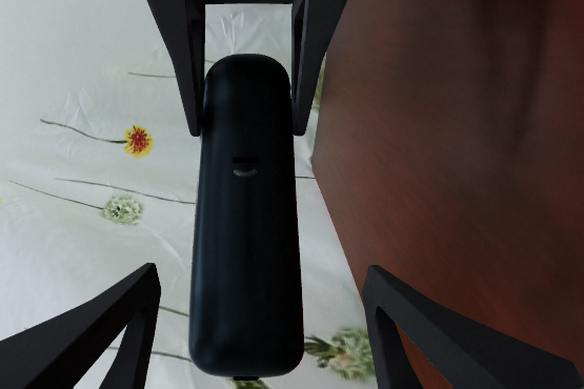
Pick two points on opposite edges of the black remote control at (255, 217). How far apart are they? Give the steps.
Real size ≈ 4.0 cm
Edges: (194, 217), (297, 217)
Size in the image = 297 − 194 = 103 px
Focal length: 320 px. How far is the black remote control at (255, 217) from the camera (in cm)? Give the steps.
Depth = focal length × real size ÷ size in the image = 320 × 4.0 ÷ 103 = 12.4 cm
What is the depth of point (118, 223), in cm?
44.7
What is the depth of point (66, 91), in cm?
58.3
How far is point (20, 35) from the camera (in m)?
0.530
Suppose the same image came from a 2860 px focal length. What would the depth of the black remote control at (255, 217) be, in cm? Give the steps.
Depth = focal length × real size ÷ size in the image = 2860 × 4.0 ÷ 103 = 111.1 cm
